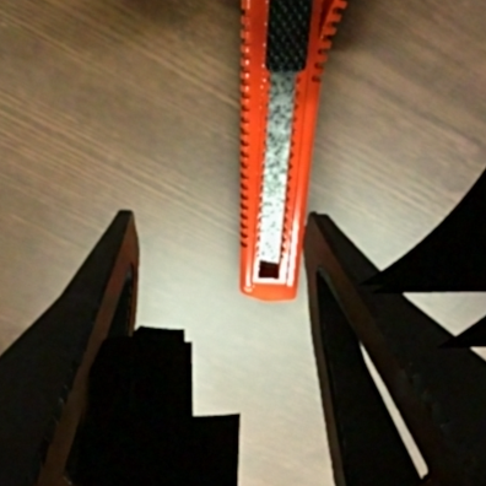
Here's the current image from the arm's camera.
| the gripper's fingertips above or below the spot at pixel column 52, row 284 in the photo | above |
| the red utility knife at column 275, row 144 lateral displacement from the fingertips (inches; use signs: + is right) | +0.8 |
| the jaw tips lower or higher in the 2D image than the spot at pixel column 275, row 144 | lower |
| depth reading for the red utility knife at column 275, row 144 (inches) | 6.0 |
